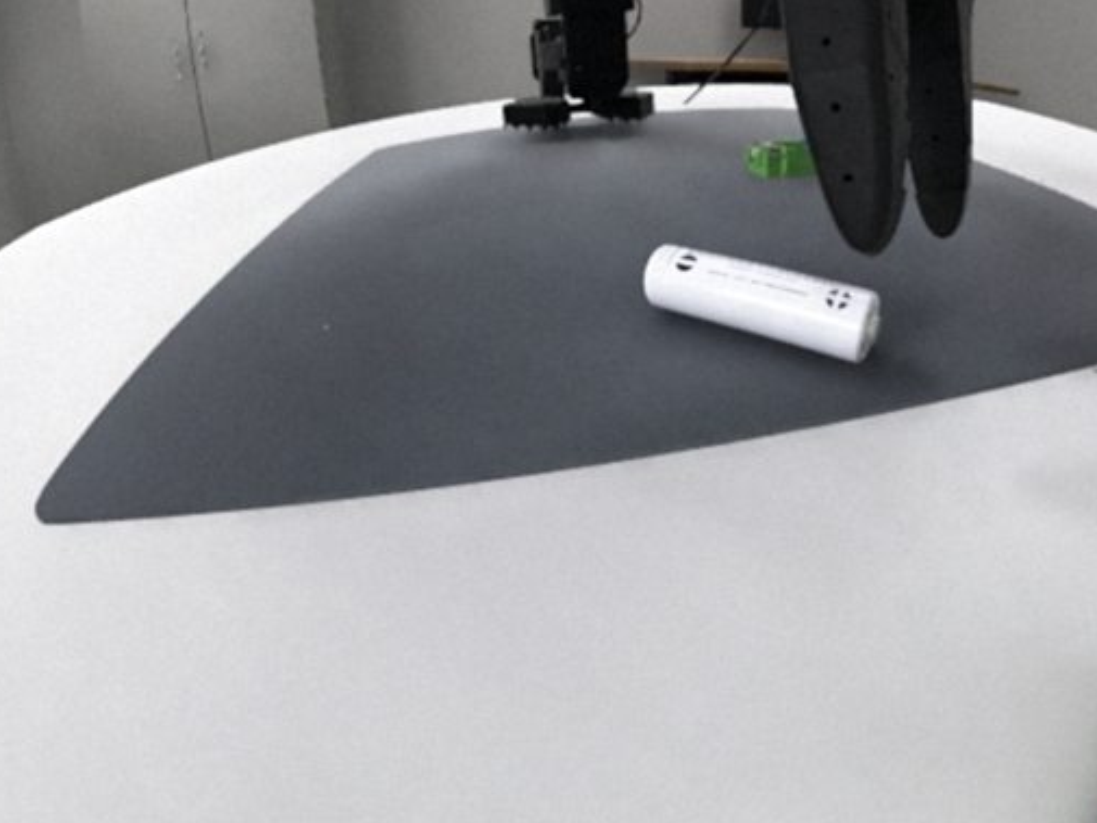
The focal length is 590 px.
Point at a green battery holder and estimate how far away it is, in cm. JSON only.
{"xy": [798, 163], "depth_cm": 24.8}
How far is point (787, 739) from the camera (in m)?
0.051
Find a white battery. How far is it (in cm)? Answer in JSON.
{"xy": [826, 307], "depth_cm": 10.5}
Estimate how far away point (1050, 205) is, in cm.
23.0
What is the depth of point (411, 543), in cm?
7.7
